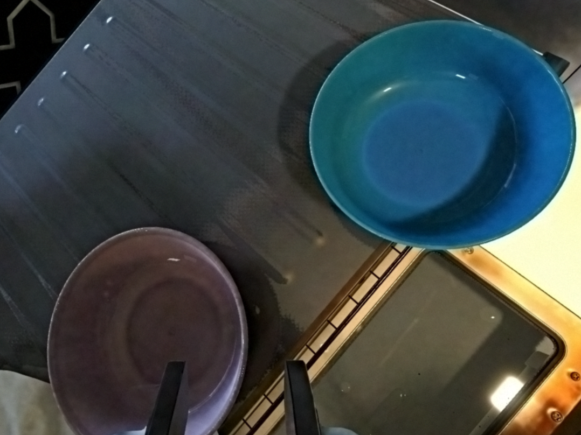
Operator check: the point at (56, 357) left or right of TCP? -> Left, judging by the image.
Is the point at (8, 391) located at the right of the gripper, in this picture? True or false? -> false
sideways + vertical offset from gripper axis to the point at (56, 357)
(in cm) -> Move the gripper 10.3 centimetres to the left and 4.1 centimetres down.
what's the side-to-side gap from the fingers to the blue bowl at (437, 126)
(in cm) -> Looks like 11.1 centimetres to the right.
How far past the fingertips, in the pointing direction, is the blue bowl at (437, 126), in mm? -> 104 millimetres.
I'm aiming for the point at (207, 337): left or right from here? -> My answer: left.
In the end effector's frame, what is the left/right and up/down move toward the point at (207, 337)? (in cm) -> The in-plane displacement from the gripper axis to the point at (207, 337) amounts to 2.0 centimetres to the left and 3.8 centimetres down.
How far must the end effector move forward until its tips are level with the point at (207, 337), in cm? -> 8.0 centimetres ahead.
